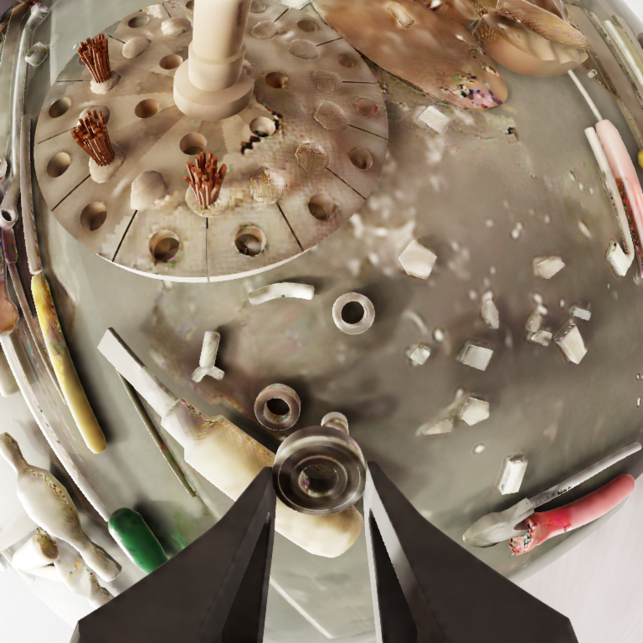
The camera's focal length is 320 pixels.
The camera's distance to the green screwdriver at (131, 541) comes out to 12.7 cm.
Looking at the bearing at (341, 496) and the red handled pliers at (590, 507), what sits nearer the lens is the bearing.
Of the small curved cylinder at (277, 290) and pixel (336, 124), the more remote from the camera is the small curved cylinder at (277, 290).
The beige wooden handled chisel at (217, 451) lies at roughly 11.1 cm from the camera.
The distance between the lens and pixel (188, 537) is 15.0 cm.
In camera coordinates, pixel (347, 140) has a depth of 10.1 cm.
